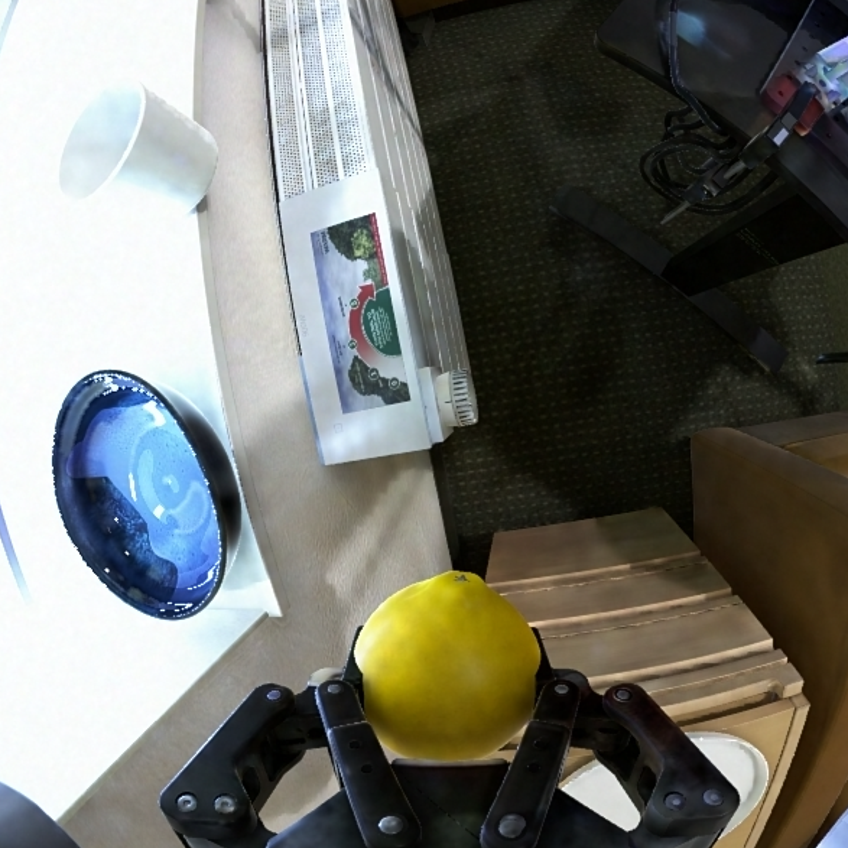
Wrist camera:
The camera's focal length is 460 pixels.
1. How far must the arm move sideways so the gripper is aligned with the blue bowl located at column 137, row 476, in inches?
left: 10.2
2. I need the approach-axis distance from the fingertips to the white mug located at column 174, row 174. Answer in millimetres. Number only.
96
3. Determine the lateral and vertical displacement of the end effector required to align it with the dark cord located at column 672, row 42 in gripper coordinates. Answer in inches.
right: 6.7, then up: 14.7
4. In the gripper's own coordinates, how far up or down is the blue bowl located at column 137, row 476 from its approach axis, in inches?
up: 1.2
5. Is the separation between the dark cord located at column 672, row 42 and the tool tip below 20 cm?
No.
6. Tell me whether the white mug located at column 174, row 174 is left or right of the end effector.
left
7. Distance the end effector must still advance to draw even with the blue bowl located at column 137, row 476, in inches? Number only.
6.2
